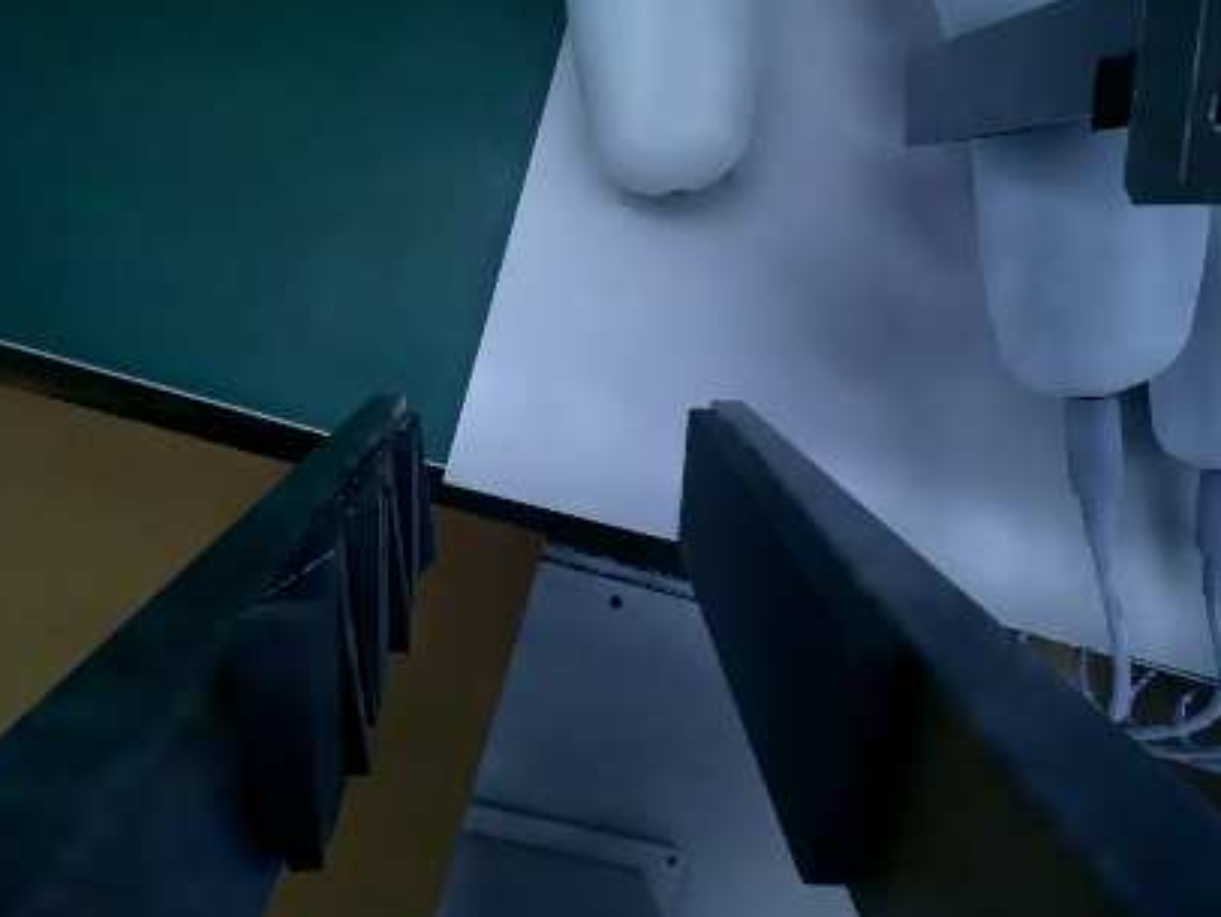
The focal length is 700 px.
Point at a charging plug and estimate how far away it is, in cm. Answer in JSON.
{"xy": [1084, 419], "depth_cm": 16.6}
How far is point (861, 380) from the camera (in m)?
0.200
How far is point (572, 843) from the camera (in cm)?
48.6
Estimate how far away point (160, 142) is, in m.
0.179
